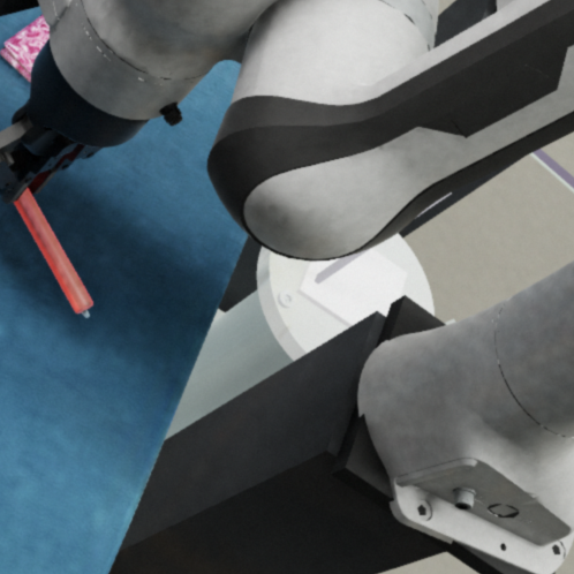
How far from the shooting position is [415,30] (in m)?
0.601

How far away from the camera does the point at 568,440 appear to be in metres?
0.848

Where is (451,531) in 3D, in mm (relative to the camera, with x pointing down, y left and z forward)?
(184, -123, 926)

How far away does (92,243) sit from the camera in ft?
2.864

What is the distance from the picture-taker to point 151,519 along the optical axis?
1.172 metres

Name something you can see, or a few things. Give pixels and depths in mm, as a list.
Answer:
- long red stick (72, 278): 804 mm

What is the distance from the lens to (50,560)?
30.12 inches

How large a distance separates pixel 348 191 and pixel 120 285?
0.357 metres

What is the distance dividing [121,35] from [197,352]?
0.328 meters

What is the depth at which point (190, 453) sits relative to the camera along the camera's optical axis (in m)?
1.191

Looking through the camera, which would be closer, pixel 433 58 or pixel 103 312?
pixel 433 58

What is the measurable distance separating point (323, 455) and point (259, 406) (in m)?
0.185

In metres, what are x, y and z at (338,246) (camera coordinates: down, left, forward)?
(-0.020, -0.024, 0.580)

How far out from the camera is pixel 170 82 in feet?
2.087

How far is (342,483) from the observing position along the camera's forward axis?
94.9 cm

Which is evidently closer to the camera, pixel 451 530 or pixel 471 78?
pixel 471 78

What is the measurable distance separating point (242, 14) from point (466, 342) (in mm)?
359

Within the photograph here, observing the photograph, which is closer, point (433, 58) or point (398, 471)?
point (433, 58)
